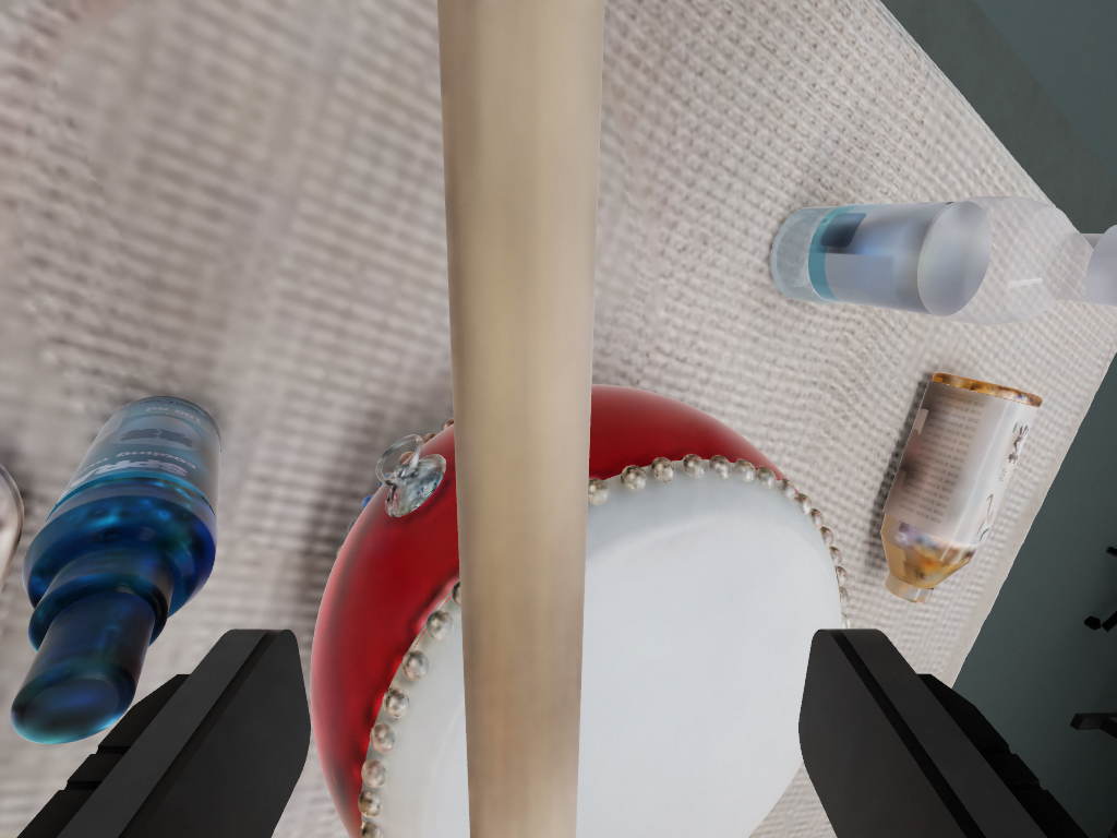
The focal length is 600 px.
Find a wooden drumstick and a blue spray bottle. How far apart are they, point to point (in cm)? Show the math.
Wooden drumstick: at (512, 334), depth ≈ 5.8 cm
Blue spray bottle: at (140, 461), depth ≈ 17.1 cm
Offset across the image ≈ 11.7 cm
Depth offset = 17.1 - 5.8 = 11.3 cm
Straight-line distance = √(offset across the image² + depth offset²) = √(11.7² + 11.3²) = 16.3 cm
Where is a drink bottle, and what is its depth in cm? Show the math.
Pixel: (941, 516)
Opposite edges: (913, 584), (988, 383)
Span in pixels = √((988 - 913)² + (584 - 383)²) = 215 px
True span ≈ 15.7 cm
Distance from the camera = focal length × true span / span in pixels = 600 × 15.7 / 215 = 43.8 cm
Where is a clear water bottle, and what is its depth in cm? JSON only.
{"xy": [998, 285], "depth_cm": 24.7}
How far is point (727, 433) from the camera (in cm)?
24.8
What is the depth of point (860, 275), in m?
0.301
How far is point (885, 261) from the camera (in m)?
0.286
